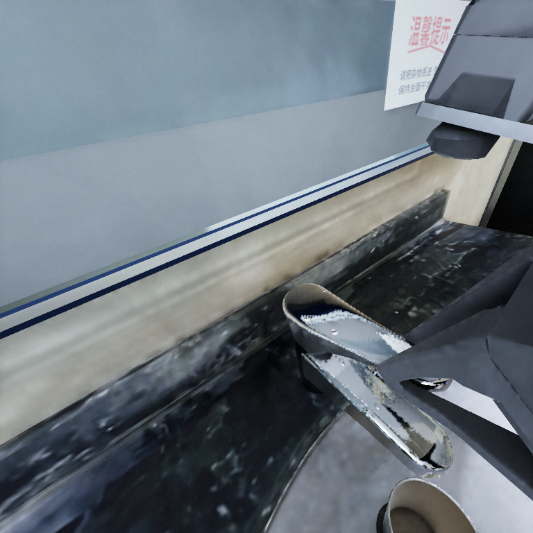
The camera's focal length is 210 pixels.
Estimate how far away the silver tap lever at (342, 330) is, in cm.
16.5
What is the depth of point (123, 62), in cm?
9.3
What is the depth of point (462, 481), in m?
0.275
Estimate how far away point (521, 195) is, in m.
1.237
